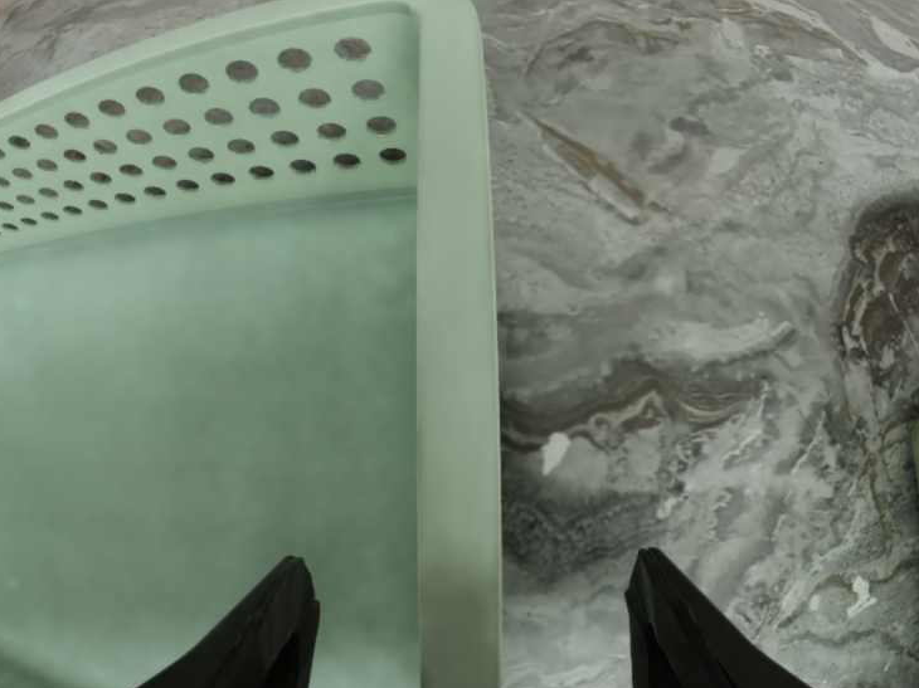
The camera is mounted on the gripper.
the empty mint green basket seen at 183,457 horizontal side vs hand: left
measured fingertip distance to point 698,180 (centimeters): 14.8
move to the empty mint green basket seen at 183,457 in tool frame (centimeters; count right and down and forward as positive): -9.7, +2.9, +6.4
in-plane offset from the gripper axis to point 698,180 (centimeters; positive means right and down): +7.8, -5.4
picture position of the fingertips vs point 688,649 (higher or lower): higher
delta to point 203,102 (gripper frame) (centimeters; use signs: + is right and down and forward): -7.2, -8.2, +7.7
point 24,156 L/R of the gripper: left
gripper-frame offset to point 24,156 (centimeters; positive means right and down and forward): -14.8, -7.6, +8.1
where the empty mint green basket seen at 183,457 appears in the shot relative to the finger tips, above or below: above
